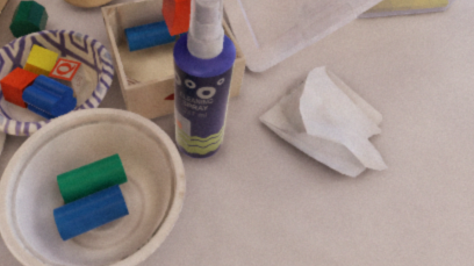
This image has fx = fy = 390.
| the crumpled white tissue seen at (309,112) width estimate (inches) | 4.8 |
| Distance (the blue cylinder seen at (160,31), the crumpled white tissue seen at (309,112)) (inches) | 7.9 |
